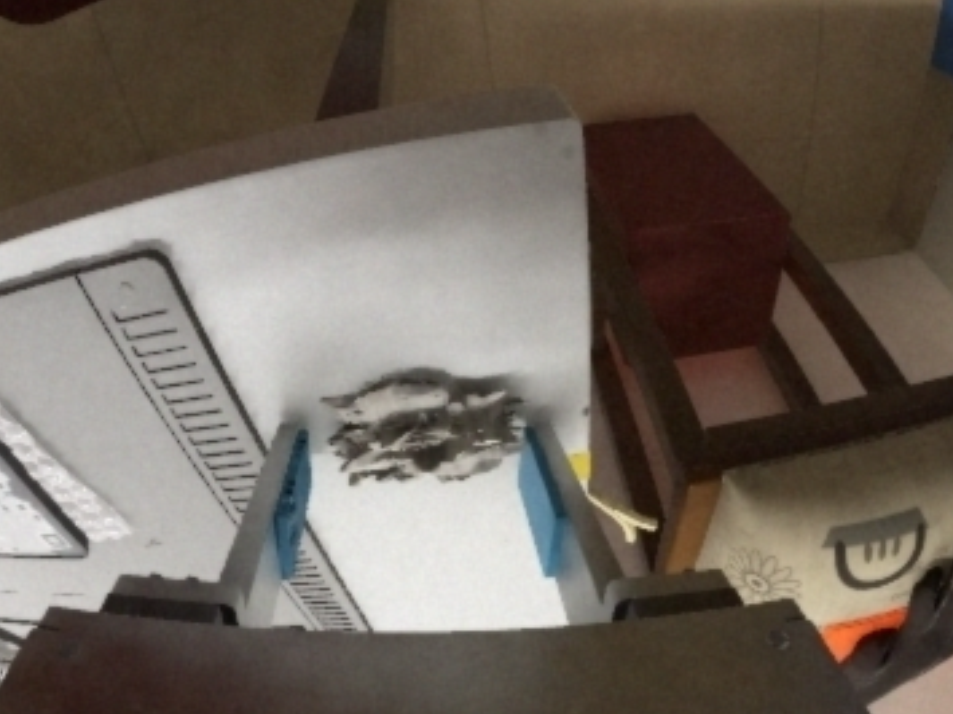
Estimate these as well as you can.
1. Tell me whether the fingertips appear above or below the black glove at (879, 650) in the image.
The fingertips appear above the black glove at (879, 650) in the image.
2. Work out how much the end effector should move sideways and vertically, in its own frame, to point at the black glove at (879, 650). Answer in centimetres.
It's 34.7 centimetres right and 22.3 centimetres down.
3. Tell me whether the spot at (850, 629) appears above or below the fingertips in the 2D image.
The spot at (850, 629) appears below the fingertips in the 2D image.
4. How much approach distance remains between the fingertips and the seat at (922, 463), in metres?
0.109 metres forward.
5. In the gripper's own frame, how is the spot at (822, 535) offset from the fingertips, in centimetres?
The gripper should go 26.6 centimetres right, 12.9 centimetres down and 9.5 centimetres forward.
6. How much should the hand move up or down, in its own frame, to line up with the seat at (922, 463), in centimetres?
Shift 9.1 centimetres down.
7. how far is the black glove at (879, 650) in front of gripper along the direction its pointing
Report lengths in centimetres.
The black glove at (879, 650): 6.0 centimetres.
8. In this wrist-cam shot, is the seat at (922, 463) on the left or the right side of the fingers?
It's right for the seat at (922, 463).
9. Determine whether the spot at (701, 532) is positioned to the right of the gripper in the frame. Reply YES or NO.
YES
